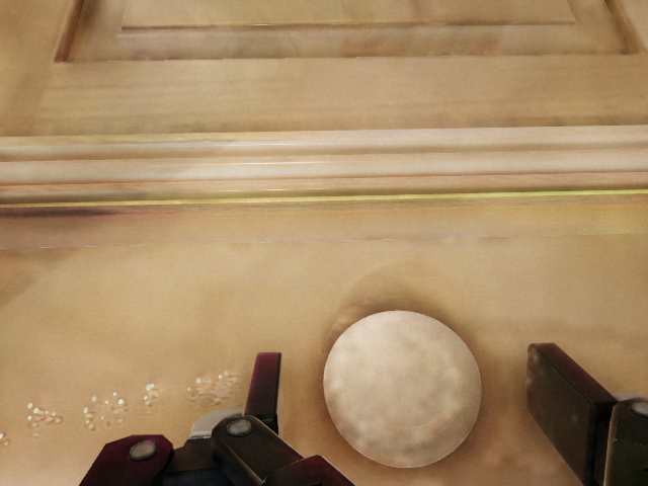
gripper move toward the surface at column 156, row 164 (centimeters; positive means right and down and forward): [-8, -5, 6]
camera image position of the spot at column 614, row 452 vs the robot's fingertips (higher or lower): lower
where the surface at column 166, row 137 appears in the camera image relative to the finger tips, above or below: above
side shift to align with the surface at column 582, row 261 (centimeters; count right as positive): 7
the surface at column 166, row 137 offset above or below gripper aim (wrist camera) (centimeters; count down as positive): -6
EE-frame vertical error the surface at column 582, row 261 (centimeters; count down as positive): -2
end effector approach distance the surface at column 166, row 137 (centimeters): 6
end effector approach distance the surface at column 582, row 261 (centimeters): 4
